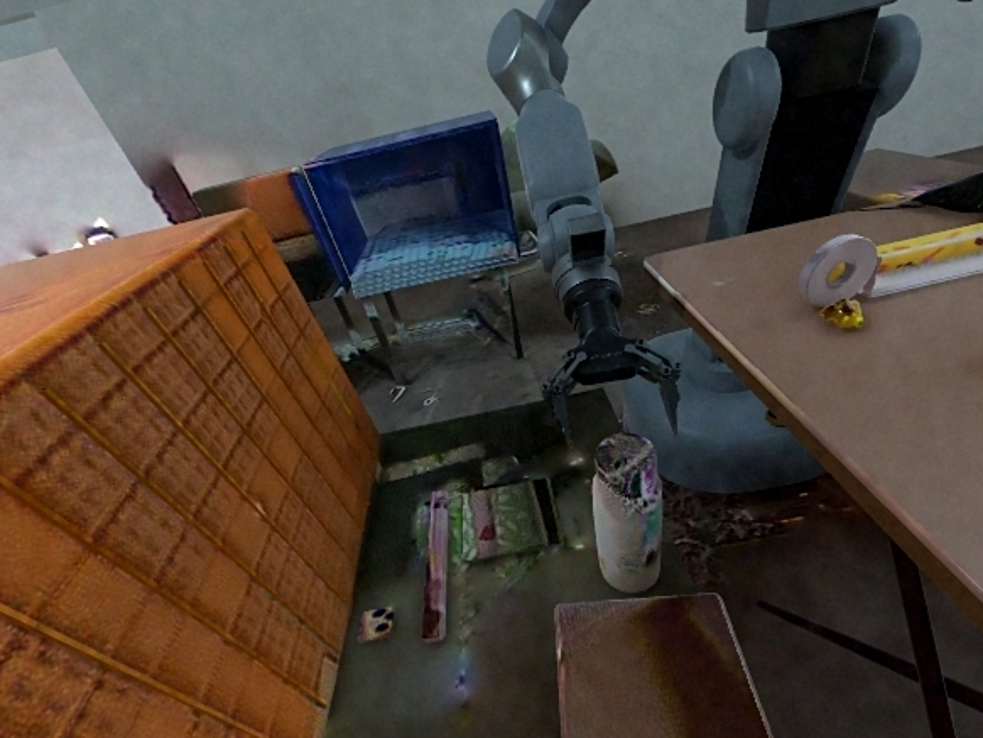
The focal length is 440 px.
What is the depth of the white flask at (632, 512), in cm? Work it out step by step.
Actual size ≈ 6.8 cm
Edges: (592, 512), (662, 512)
Size in the image = 662 − 592 = 70 px
Depth = focal length × actual size ÷ size in the image = 440 × 6.8 ÷ 70 = 42.7 cm
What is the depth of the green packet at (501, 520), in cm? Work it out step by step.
Actual size ≈ 13.4 cm
Edges: (461, 528), (555, 510)
Size in the image = √((555 − 461)² + (528 − 510)²) = 96 px
Depth = focal length × actual size ÷ size in the image = 440 × 13.4 ÷ 96 = 61.4 cm
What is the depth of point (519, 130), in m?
0.616
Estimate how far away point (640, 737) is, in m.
0.297
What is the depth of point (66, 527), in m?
0.260
